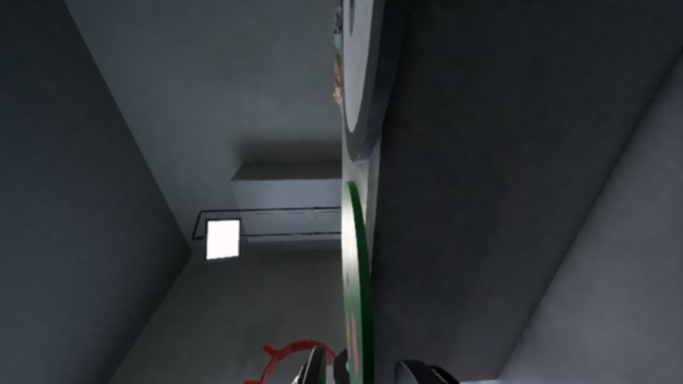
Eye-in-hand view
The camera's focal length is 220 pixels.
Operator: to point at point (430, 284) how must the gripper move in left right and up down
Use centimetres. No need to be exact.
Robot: 3 to the right and 2 up
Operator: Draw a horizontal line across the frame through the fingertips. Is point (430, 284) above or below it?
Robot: above
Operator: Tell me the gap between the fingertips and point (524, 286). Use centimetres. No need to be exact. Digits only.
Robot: 9
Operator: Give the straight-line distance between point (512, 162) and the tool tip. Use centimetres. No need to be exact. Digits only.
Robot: 9
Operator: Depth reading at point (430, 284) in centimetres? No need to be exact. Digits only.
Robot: 10
